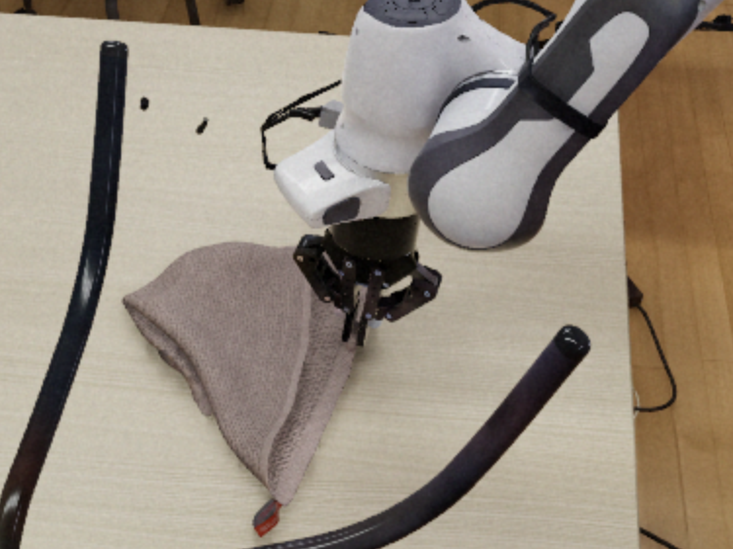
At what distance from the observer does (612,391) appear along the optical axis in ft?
4.058

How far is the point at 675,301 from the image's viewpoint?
2418 mm

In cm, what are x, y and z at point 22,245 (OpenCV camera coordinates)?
(-34.2, -2.9, 137.8)

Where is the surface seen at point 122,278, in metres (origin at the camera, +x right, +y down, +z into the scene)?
(-0.237, 0.004, 1.342)

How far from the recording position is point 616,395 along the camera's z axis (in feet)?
4.046

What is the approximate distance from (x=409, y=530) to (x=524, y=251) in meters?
0.883

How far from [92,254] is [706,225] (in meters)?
2.096

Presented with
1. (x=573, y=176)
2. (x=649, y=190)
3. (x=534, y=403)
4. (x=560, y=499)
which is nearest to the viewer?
(x=534, y=403)

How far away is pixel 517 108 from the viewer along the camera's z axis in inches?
35.97

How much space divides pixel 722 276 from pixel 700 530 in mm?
598

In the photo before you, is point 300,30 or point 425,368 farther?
point 300,30

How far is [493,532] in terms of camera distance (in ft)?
3.651

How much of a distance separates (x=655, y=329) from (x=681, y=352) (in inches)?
2.60

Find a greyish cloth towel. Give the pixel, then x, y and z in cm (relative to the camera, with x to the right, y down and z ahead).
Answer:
[237, 303], at (-11.9, 2.7, 127.9)

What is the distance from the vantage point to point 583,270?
1.364m

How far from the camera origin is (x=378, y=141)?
41.41 inches

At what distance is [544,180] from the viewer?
3.081ft

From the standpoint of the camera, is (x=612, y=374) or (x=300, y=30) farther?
(x=300, y=30)
